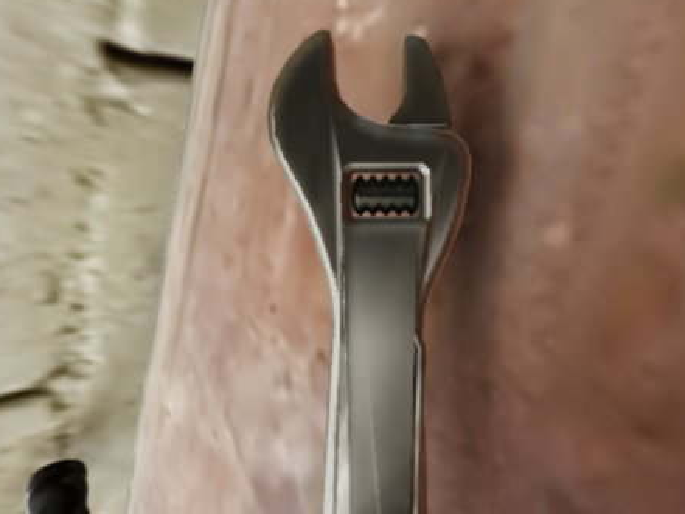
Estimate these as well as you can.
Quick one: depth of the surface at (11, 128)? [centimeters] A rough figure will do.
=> Maybe 26cm.
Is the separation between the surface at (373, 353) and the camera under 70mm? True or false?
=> false
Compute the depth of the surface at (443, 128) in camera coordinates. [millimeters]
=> Depth: 103mm.
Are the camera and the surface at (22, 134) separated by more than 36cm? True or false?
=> false
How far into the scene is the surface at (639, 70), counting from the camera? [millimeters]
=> Looks like 91mm.
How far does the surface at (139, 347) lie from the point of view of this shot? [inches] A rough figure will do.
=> Approximately 15in.
